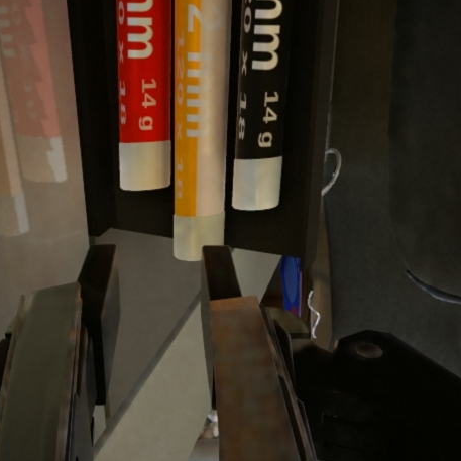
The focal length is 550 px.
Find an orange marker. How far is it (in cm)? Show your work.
Pixel: (206, 132)
Edge pixels: (174, 123), (226, 124)
Size in the image = sqrt((226 - 174)**2 + (124 - 123)**2) = 52 px
Actual size ~ 1.6 cm
Distance = focal length * actual size / size in the image = 550 * 1.6 / 52 = 16.9 cm
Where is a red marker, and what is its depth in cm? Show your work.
Pixel: (144, 59)
Edge pixels: (119, 88), (170, 88)
Size in the image = 170 - 119 = 51 px
Actual size ~ 1.7 cm
Distance = focal length * actual size / size in the image = 550 * 1.7 / 51 = 18.3 cm
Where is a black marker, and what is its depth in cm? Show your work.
Pixel: (259, 168)
Edge pixels: (238, 96), (286, 99)
Size in the image = sqrt((286 - 238)**2 + (99 - 96)**2) = 48 px
Actual size ~ 1.4 cm
Distance = focal length * actual size / size in the image = 550 * 1.4 / 48 = 16.0 cm
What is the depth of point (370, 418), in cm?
9.2
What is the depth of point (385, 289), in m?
1.107
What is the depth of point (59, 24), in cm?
16.8
